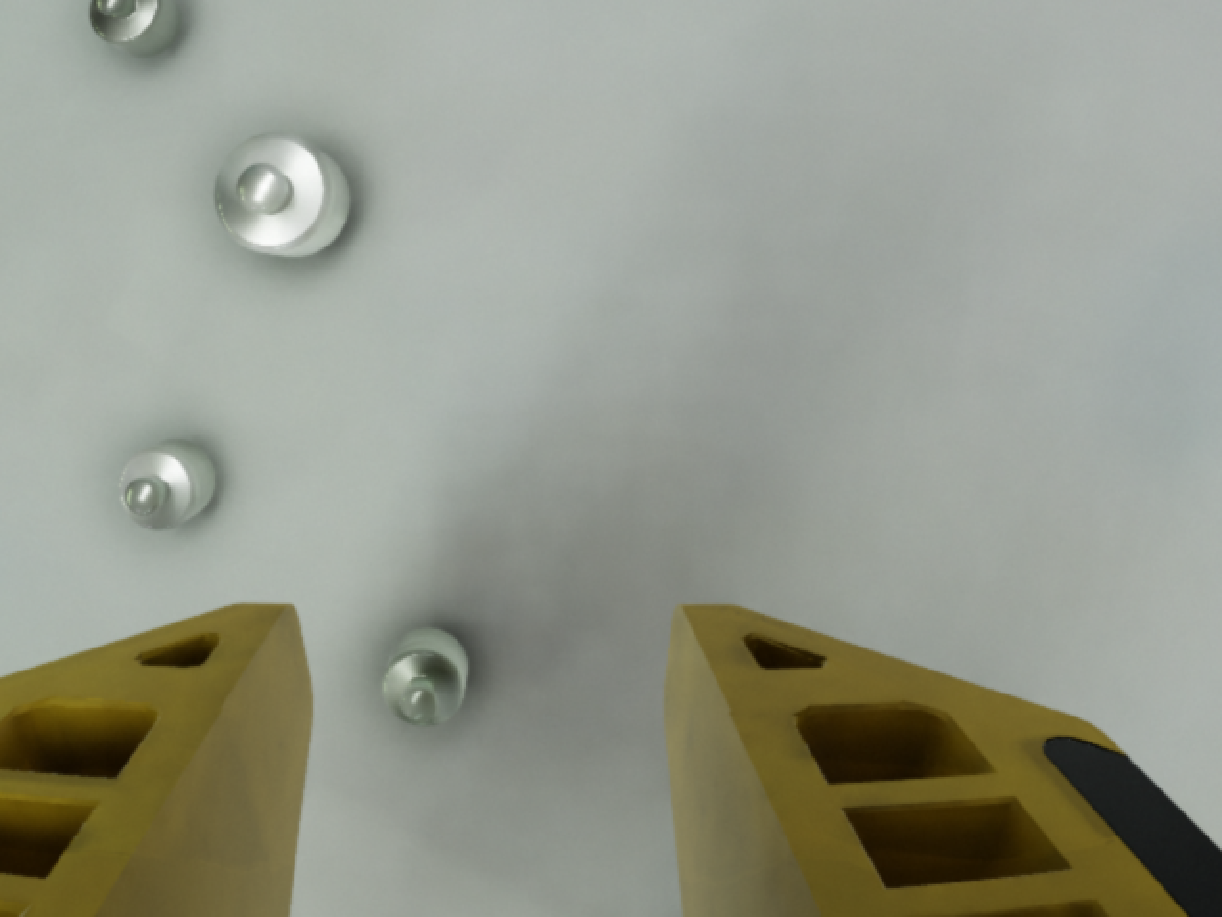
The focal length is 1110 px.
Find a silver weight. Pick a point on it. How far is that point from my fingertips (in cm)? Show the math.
Where the fingertips would meet: pixel (485, 652), depth ≈ 9.7 cm
Silver weight: pixel (263, 204), depth ≈ 16.2 cm
Ahead = object depth - fingertip depth = 16.2 - 9.7 = 6.5 cm
Right of the fingertips ≈ -3.6 cm
Down from the fingertips ≈ -5.6 cm
Straight-line distance = √(ahead² + right² + down²) = √(6.5² + (-3.6)² + (-5.6)²) = 9.3 cm
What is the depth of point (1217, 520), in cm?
19.7
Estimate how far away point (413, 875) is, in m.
0.21
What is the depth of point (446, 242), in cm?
19.0
